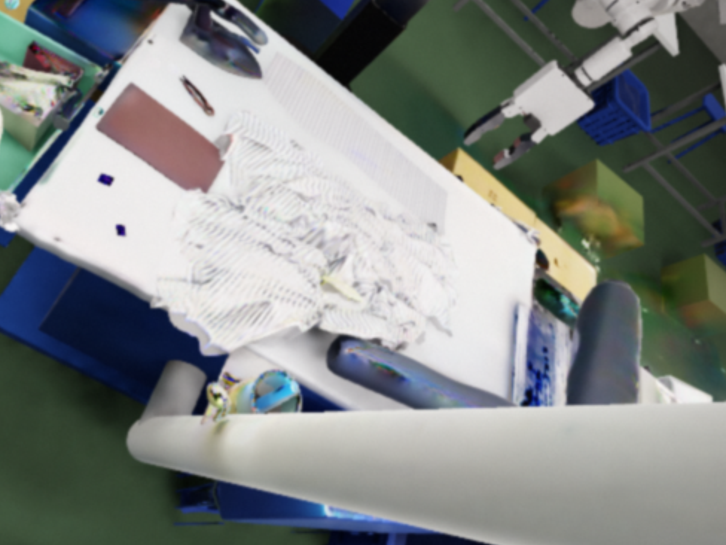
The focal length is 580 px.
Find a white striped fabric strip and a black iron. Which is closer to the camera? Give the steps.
White striped fabric strip: at (317, 96), depth ~ 147.3 cm
Black iron: at (201, 33), depth ~ 127.4 cm
Depths: 127.4 < 147.3
Answer: black iron
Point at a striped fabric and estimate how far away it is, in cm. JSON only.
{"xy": [281, 171], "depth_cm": 126.4}
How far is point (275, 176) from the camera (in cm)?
126.2
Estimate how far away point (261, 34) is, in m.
1.261
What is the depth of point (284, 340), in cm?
116.8
